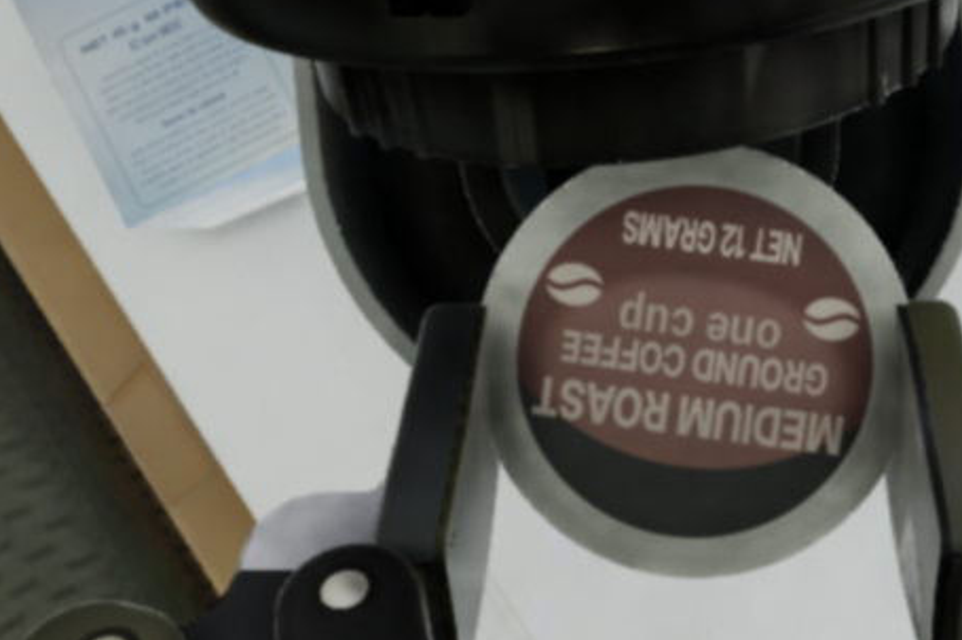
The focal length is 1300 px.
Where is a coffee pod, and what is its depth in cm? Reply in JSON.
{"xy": [711, 320], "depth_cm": 14.5}
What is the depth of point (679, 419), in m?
0.146
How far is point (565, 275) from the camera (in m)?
0.146
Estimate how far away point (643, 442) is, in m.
0.146
